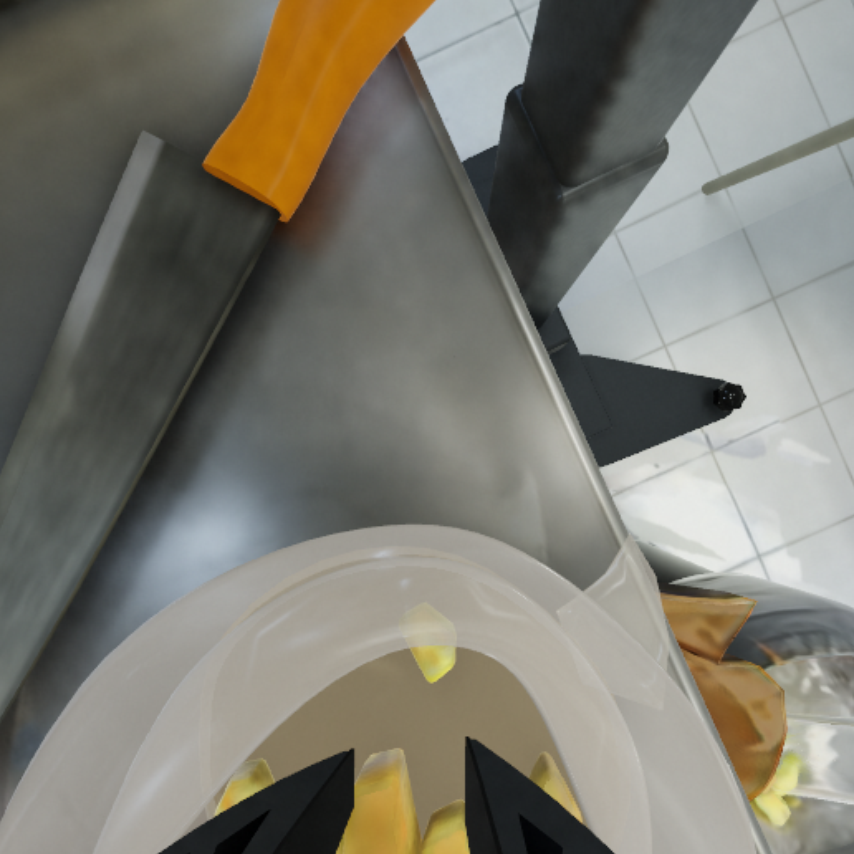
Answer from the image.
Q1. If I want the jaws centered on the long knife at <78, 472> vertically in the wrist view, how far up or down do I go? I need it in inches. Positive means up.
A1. +2.1

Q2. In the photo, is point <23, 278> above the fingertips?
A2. yes

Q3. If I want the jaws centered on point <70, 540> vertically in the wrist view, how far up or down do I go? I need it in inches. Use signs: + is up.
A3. +1.3

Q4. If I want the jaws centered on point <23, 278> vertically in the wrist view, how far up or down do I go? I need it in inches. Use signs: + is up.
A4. +4.5

